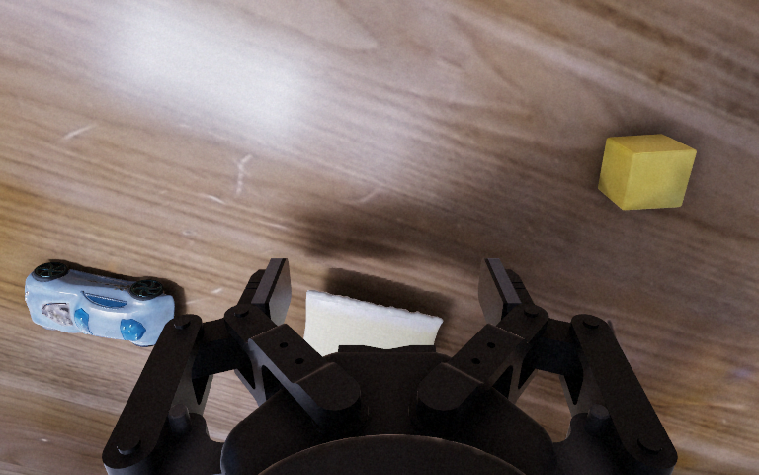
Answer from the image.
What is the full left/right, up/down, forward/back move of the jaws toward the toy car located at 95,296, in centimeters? 14.2cm to the left; 1.9cm down; 0.6cm forward
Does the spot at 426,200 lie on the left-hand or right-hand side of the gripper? right
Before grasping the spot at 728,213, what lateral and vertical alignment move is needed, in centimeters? 16.8cm to the right; 1.9cm up
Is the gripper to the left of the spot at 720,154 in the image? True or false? true
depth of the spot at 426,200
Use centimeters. ~21.2cm
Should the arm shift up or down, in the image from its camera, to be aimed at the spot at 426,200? up
